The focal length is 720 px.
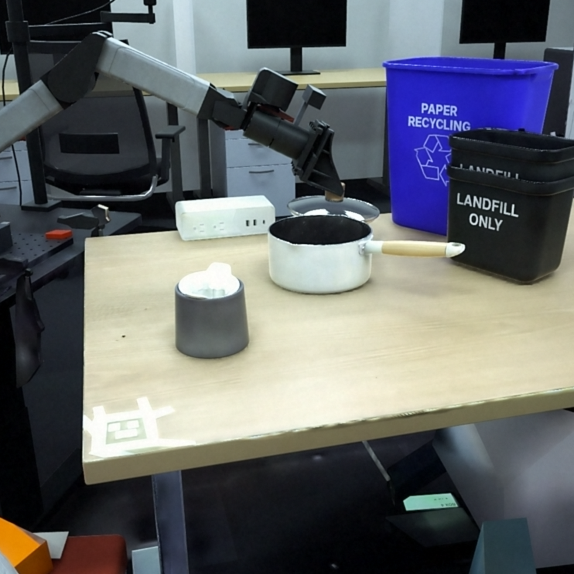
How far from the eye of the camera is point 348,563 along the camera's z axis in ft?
5.235

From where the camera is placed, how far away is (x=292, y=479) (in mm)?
1873

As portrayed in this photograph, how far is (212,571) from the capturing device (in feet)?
5.175

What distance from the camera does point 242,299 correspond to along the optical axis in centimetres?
90.2

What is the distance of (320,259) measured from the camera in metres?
1.061

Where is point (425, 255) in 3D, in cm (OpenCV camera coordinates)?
(19.9, -4.6, 103.3)

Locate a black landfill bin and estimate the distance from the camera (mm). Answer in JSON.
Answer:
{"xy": [488, 210], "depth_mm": 1113}

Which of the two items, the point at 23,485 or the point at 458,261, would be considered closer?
the point at 458,261

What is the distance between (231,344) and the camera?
0.898 metres

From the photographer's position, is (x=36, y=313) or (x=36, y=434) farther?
(x=36, y=434)

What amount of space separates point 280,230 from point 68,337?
172.3 cm

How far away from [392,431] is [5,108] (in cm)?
84.6

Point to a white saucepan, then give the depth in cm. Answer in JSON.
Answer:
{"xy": [310, 242], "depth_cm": 121.8}

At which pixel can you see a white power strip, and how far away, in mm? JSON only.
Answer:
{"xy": [191, 221], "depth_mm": 1320}

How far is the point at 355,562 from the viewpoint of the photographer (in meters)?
1.597

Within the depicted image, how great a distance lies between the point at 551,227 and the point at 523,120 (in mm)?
234

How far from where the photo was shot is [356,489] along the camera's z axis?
183.4cm

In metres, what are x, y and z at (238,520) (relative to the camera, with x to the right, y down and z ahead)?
(-0.116, 0.559, 1.730)

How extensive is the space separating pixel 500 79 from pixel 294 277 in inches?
18.75
